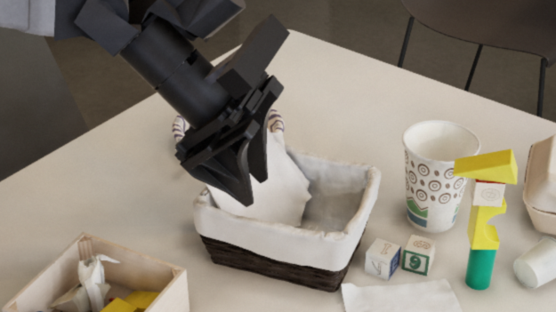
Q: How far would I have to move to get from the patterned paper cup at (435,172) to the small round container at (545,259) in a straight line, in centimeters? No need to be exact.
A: approximately 15 centimetres
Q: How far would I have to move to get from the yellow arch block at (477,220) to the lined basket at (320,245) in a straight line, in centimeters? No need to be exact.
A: approximately 17 centimetres
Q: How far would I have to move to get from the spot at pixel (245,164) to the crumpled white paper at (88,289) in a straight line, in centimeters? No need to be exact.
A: approximately 22 centimetres
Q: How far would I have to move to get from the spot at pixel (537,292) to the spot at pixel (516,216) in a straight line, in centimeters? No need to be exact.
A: approximately 13 centimetres
